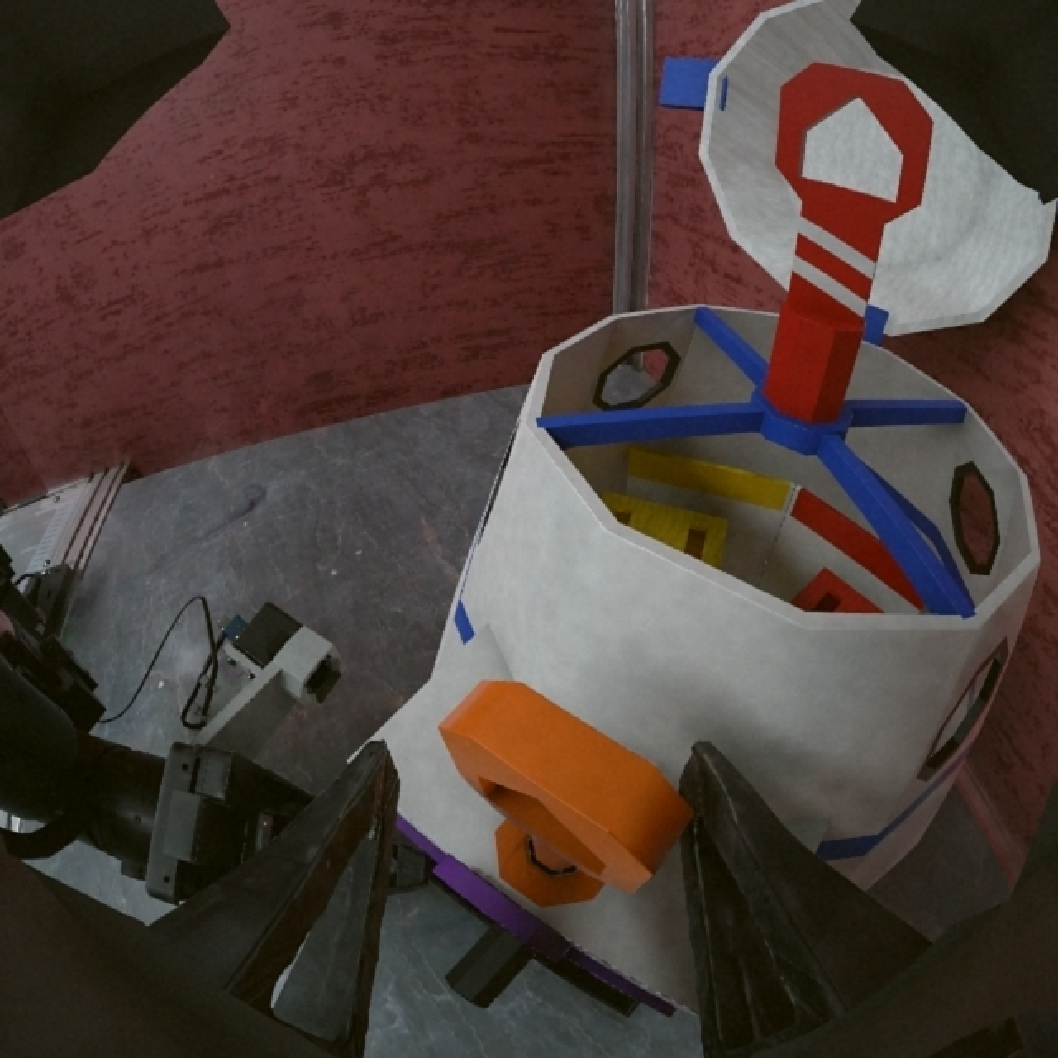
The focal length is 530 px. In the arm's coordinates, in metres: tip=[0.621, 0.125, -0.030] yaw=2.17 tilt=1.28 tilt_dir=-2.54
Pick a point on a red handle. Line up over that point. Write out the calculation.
Red handle: at (814, 308)
Spot straight below the gripper: (539, 777)
Offset right in the picture: about 0.082 m
Offset up in the picture: about 0.104 m
Picture right, in the arm's axes = (cos(yaw), sin(yaw)) = (cos(2.17), sin(2.17)) = (-0.564, 0.826)
Picture up, in the arm's axes = (-sin(yaw), cos(yaw)) = (-0.826, -0.564)
Move = offset right * picture right + offset up * picture up = 0.082 * (-0.564, 0.826) + 0.104 * (-0.826, -0.564) = (-0.132, 0.009) m
Goal = tip + move = (0.621, 0.125) + (-0.132, 0.009) = (0.489, 0.134) m
Distance to move = sqrt((-0.132)^2 + 0.009^2) = 0.132 m
Lined up to begin with (within 0.02 m)? 0.132 >= 0.02, so no
